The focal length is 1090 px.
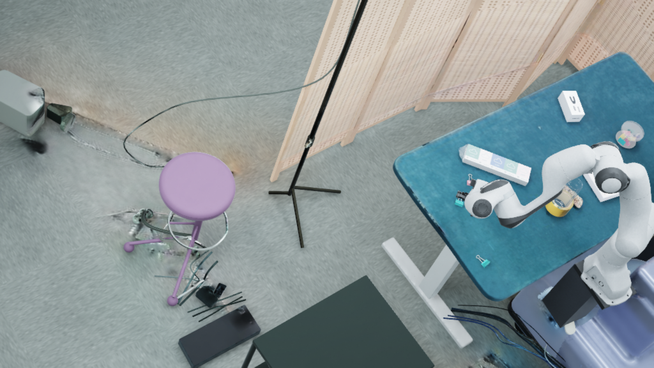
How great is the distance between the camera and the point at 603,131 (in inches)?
185.50

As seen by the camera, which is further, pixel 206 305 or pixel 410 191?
pixel 206 305

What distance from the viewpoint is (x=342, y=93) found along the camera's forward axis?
472.7 cm

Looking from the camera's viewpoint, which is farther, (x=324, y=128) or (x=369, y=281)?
(x=324, y=128)

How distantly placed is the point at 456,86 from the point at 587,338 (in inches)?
58.11

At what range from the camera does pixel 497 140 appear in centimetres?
454.5

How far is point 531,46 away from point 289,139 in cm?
130.4

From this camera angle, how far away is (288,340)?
150.12 inches

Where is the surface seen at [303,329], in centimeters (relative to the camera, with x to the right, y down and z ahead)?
(-8.5, 51.5, 385.0)

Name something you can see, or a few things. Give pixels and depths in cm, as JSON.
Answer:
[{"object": "stool", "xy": [200, 174], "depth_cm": 424.9}, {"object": "long white pack", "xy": [505, 170], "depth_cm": 443.1}]

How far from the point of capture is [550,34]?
511.7 cm

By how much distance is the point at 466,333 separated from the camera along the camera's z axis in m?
4.832

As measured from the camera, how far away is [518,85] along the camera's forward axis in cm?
544.8

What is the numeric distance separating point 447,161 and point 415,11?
645mm

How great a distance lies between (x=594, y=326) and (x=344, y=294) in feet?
4.120

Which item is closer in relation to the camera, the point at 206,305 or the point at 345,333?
the point at 345,333

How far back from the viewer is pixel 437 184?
435.1 cm

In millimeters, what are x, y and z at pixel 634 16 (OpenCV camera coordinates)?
(1515, -826, 5351)
